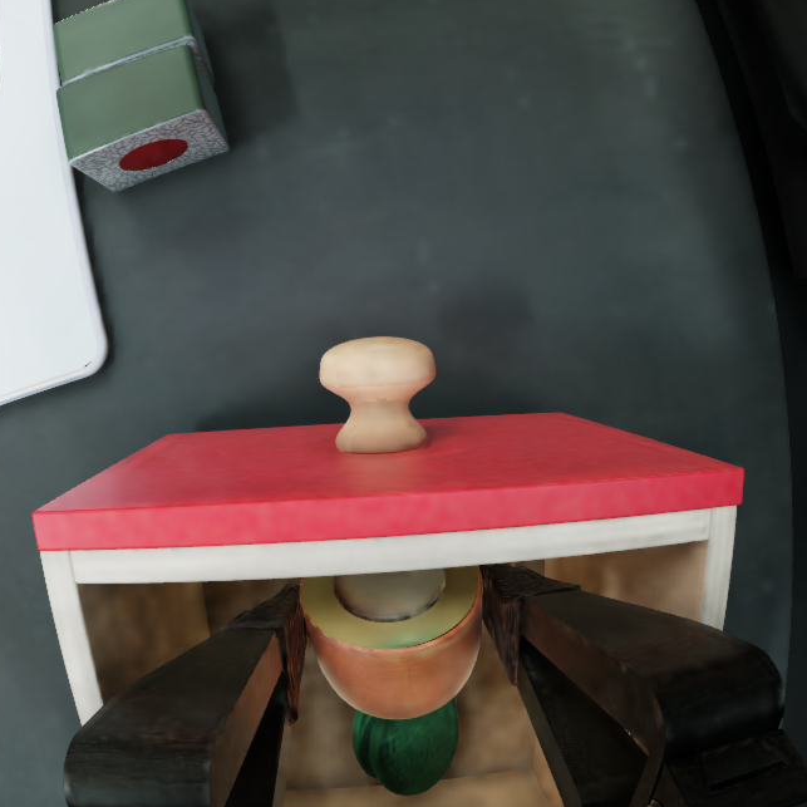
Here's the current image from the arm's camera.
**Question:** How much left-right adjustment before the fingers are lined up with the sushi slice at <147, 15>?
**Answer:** 59 millimeters left

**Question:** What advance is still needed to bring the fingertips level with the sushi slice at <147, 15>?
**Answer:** around 47 millimeters

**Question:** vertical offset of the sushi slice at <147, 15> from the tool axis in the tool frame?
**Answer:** 137 millimeters up

